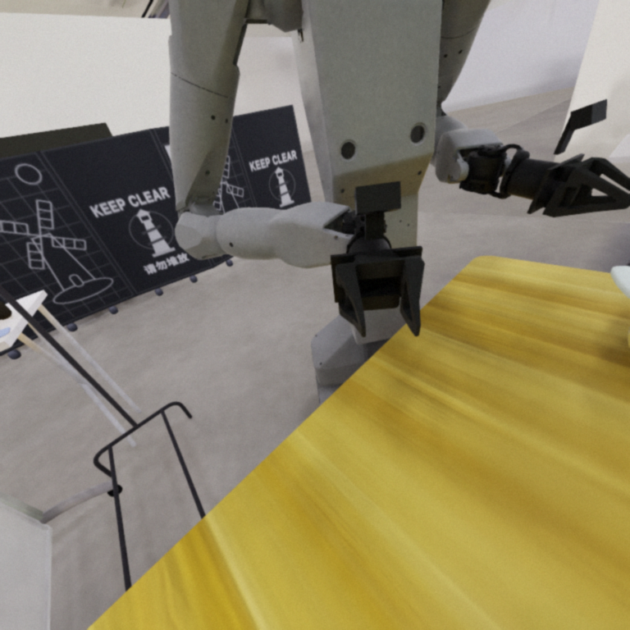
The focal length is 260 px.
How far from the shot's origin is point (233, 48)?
0.442 metres

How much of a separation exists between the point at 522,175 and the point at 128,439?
177.2 cm

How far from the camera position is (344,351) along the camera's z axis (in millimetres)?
1045

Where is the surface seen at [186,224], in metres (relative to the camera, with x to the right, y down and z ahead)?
(-0.286, -0.202, 0.590)

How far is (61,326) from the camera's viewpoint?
1.175m

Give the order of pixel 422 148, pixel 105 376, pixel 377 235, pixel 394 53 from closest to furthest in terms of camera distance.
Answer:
pixel 377 235
pixel 394 53
pixel 422 148
pixel 105 376

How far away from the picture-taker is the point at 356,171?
18.49 inches

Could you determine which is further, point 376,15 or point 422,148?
point 422,148

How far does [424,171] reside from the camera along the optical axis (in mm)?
503

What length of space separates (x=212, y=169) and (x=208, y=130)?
81mm

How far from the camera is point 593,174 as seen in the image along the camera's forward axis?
36.6 centimetres

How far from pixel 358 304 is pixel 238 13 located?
0.513 m

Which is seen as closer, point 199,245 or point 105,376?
point 199,245

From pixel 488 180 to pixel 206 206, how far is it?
1.939ft

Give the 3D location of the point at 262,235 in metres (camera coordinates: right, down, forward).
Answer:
(-0.096, -0.144, 0.481)

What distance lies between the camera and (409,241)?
616 millimetres

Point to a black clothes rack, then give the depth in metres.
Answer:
(124,554), 0.839 metres

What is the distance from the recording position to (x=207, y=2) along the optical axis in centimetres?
39.8
